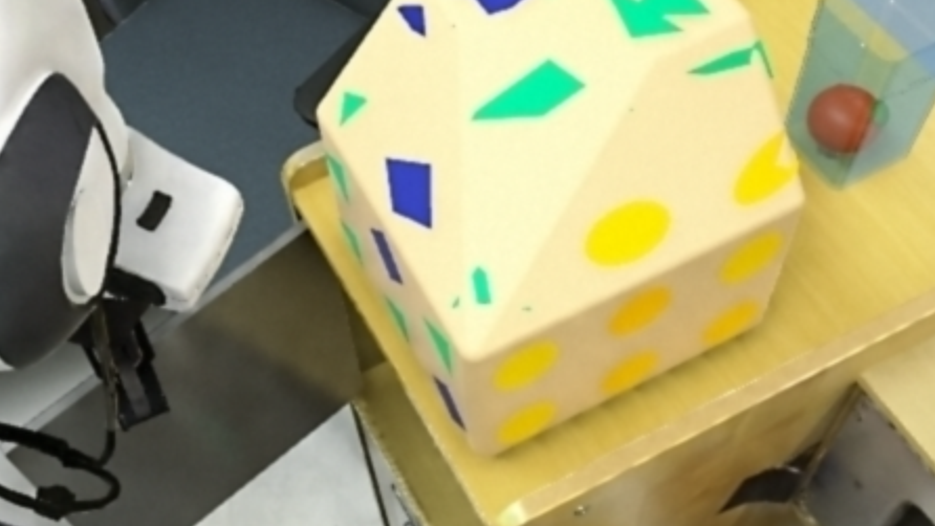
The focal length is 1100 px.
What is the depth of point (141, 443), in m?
0.74
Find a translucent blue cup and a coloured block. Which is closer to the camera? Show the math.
Translucent blue cup: pixel (902, 47), depth ≈ 61.6 cm
Coloured block: pixel (585, 130), depth ≈ 48.6 cm
Comparison: 48.6 < 61.6
Answer: coloured block
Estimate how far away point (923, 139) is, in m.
0.66
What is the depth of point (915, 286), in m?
0.61
